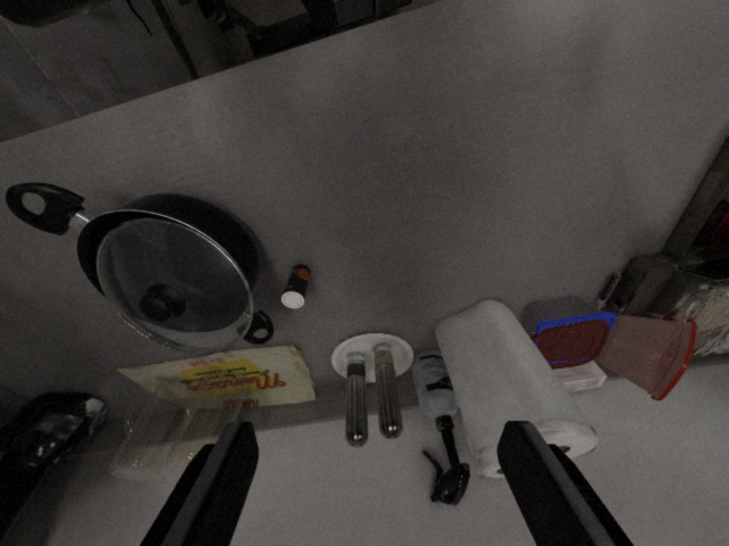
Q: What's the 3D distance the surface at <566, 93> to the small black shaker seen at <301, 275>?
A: about 50.4 cm
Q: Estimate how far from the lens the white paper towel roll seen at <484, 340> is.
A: about 52.5 cm
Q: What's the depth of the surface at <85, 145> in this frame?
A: about 36.7 cm
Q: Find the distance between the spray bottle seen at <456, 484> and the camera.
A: about 48.3 cm
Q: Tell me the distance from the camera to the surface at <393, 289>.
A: about 55.6 cm
